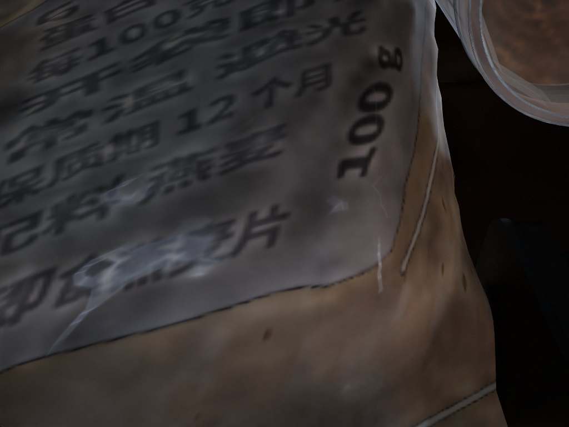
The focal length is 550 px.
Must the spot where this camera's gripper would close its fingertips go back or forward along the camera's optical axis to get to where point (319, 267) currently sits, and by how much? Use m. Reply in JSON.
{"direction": "back", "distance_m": 0.025}

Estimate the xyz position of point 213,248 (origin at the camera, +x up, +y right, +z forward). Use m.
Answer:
(-0.005, -0.009, 0.070)

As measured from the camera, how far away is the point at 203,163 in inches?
2.79

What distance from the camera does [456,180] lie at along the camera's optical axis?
0.183 m

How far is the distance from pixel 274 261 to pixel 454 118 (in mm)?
157

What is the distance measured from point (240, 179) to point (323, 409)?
0.113ft

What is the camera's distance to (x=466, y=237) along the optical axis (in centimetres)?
16.3

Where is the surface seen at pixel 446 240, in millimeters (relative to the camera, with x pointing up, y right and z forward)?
(-4, 24, 80)

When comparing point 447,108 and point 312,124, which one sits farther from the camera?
point 447,108

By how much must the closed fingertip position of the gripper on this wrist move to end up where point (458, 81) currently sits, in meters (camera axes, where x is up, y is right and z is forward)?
(0.060, 0.073, 0.128)

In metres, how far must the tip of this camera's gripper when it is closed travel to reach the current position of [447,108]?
0.140

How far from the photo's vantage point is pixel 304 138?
0.071 m

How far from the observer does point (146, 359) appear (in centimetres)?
7.3

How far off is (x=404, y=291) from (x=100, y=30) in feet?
0.184

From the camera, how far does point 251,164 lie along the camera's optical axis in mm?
71

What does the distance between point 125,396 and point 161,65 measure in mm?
45

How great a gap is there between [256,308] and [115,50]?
41 millimetres

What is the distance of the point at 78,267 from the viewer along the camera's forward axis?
0.071 m

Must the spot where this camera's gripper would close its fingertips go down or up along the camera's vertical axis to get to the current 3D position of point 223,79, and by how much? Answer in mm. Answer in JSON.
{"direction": "up", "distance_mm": 24}

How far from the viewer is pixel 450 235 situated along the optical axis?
0.080 metres

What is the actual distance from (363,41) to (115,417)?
6.1cm

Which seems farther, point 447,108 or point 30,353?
point 447,108

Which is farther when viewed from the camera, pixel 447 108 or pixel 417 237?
pixel 447 108

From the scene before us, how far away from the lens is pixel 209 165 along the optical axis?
7.1 cm

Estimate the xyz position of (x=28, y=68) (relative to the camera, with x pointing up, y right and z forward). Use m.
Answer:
(0.021, -0.037, 0.078)
